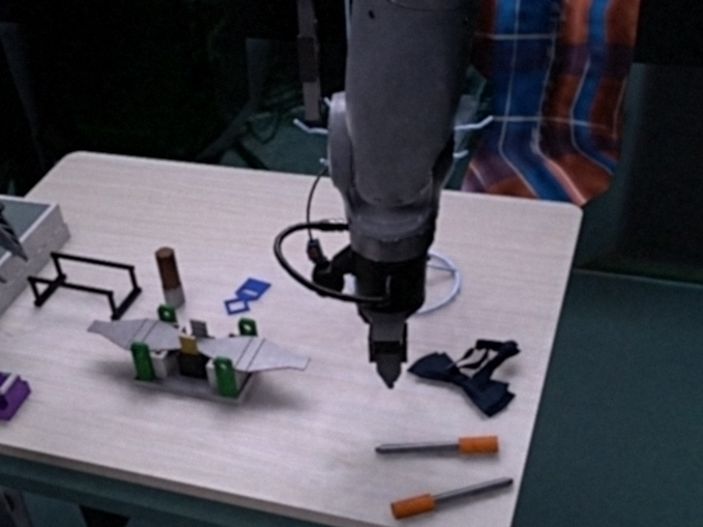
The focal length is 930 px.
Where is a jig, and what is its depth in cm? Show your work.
Pixel: (173, 380)
Endpoints: (133, 363), (250, 385)
Size in pixels = sqrt((250 - 133)^2 + (385 - 363)^2) = 119 px
True size: about 13.4 cm
Distance from the camera = focal length * true size / size in pixels = 930 * 13.4 / 119 = 104.7 cm
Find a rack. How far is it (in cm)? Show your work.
Pixel: (48, 291)
Endpoints: (27, 276), (139, 295)
Size in pixels = sqrt((139 - 27)^2 + (295 - 276)^2) = 114 px
True size: about 14.1 cm
Distance from the camera = focal length * true size / size in pixels = 930 * 14.1 / 114 = 115.0 cm
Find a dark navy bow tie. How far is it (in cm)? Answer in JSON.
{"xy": [491, 394], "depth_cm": 99.4}
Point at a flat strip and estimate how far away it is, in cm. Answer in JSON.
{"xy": [257, 355], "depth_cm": 102.2}
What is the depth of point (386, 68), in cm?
61.3
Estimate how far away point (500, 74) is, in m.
1.65
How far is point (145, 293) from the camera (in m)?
1.20
